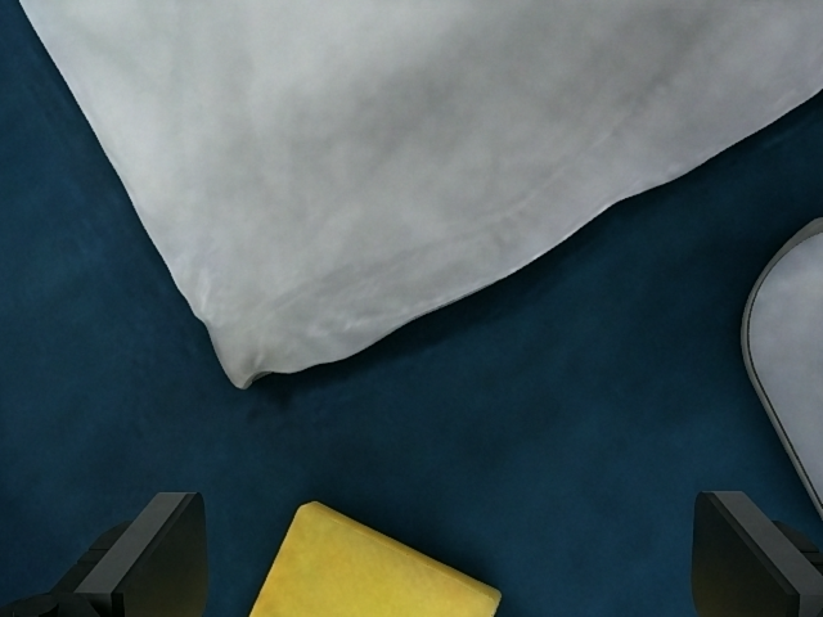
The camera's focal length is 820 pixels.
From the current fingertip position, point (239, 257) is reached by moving 0.07 metres to the left, 0.03 metres up and 0.13 metres forward.
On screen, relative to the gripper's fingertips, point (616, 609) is lower.
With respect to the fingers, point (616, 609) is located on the right.
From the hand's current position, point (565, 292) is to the right.
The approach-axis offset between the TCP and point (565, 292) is 0.14 metres.
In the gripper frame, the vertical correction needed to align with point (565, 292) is 0.02 metres up.
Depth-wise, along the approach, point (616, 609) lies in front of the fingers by 0.10 metres.
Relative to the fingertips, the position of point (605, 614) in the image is lower.
